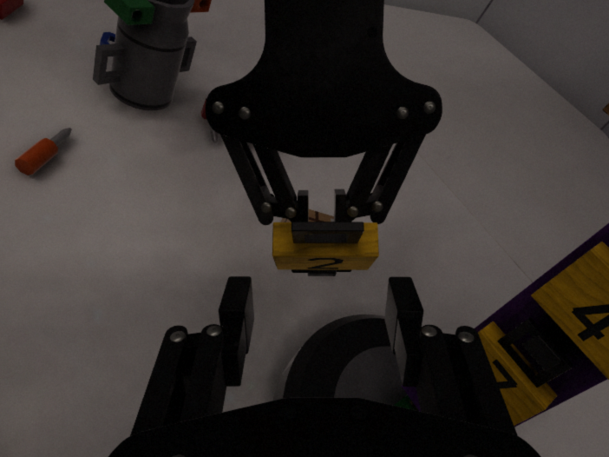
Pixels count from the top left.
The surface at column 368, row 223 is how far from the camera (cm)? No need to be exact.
16 cm
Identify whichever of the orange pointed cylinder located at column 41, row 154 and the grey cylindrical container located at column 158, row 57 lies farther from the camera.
The grey cylindrical container
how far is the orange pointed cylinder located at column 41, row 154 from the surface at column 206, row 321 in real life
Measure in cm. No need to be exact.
16 cm
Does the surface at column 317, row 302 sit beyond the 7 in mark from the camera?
Yes
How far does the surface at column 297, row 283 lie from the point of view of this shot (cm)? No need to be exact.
36 cm
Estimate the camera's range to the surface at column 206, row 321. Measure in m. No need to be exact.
0.31 m
